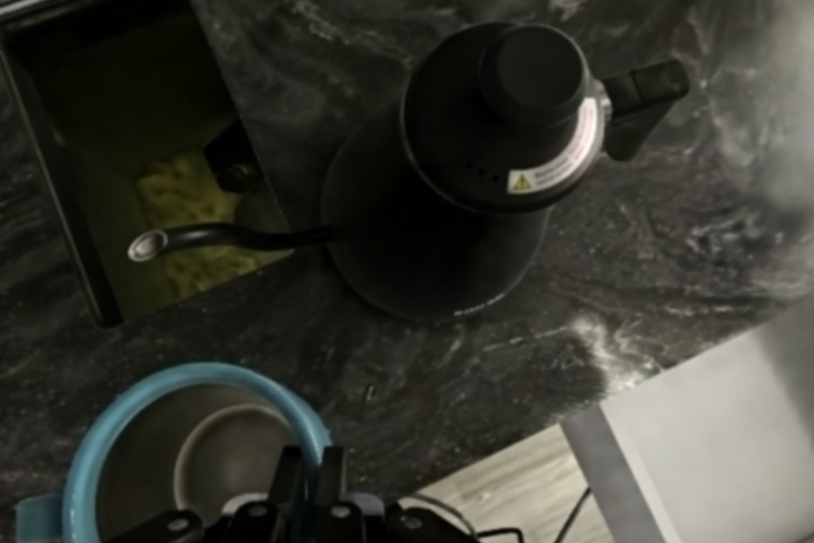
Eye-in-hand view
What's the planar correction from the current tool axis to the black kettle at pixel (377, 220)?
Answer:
That's 25 millimetres to the right and 90 millimetres up.
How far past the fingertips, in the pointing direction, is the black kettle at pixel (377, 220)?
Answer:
Approx. 92 millimetres.
